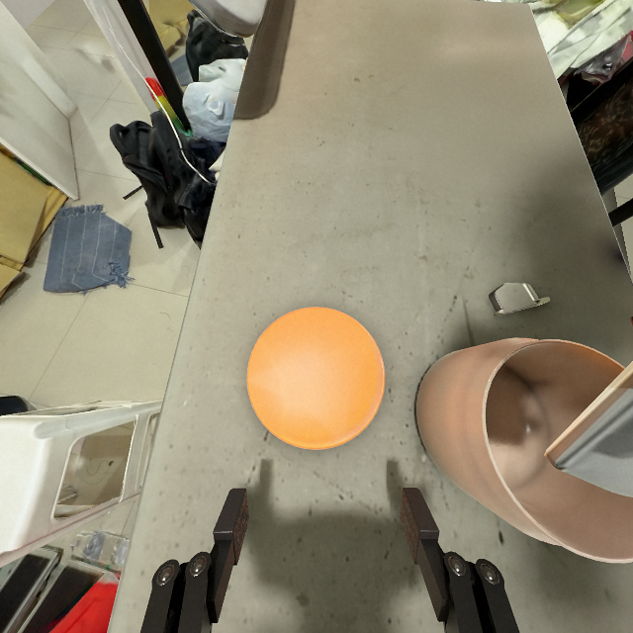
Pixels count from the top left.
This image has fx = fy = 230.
Input: I'm trying to figure out if the blue denim mat seen at (82,230) or the spot at (61,403) is closer to the camera. Which?
Output: The spot at (61,403)
Input: Verify: the white plastic stool seen at (44,436) has smaller depth from the camera than the spot at (89,345). Return a boolean.
Output: True
Input: Can you tell me which is farther away, the spot at (391,148) or the spot at (92,197)?
Output: The spot at (92,197)
Input: how far between the blue denim mat seen at (82,230) and the white plastic stool seen at (44,436)
Output: About 114.4 cm
Input: Estimate depth: the spot at (471,511).
Output: About 13.7 cm
Input: What is the depth value of the spot at (325,573)?
Output: About 12.8 cm
